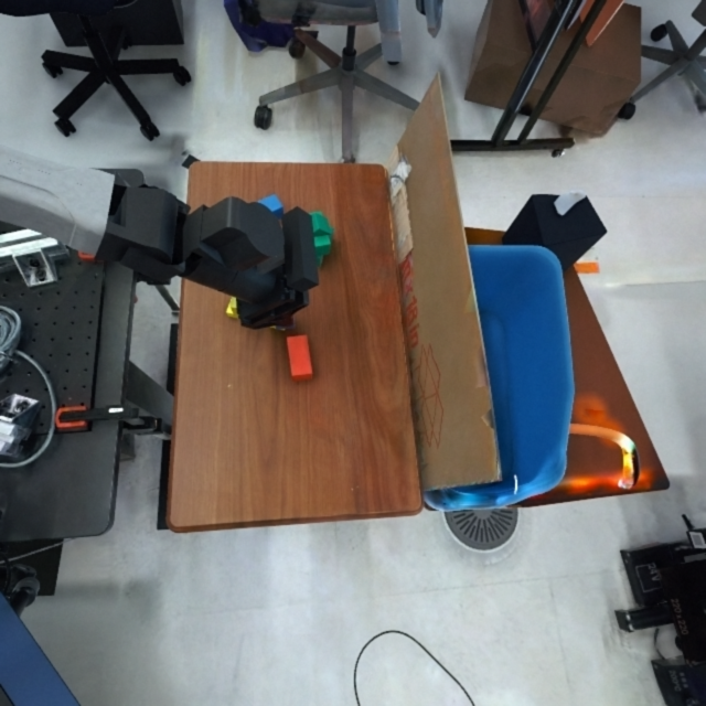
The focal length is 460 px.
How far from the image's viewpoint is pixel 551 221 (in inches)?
32.25

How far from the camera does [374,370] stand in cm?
69.6

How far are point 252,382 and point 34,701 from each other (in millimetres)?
407

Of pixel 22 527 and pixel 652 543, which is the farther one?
pixel 652 543

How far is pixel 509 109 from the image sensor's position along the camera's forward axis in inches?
63.42

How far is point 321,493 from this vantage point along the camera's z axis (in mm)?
629

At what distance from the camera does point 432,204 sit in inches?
27.00

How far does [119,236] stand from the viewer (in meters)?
0.412

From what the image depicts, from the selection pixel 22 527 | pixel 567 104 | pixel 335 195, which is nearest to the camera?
pixel 22 527

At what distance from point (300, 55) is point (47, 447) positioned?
184.5 cm

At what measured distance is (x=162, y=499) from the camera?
126.7cm

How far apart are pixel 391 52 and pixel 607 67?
911 mm

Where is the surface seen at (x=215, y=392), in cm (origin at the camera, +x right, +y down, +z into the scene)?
(-19.8, 5.6, 66.2)

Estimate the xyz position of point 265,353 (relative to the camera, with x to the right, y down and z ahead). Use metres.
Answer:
(-0.131, 0.001, 0.688)

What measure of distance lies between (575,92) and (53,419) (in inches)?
80.03

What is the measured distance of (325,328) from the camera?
711 mm

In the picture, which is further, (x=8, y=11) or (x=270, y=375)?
(x=8, y=11)

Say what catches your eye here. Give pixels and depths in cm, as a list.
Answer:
- red block (301, 354): 66.1 cm
- black chair (102, 67): 163.9 cm
- grey chair (249, 13): 129.5 cm
- cardboard backdrop (455, 360): 60.5 cm
- coiled grey cable (6, 331): 65.4 cm
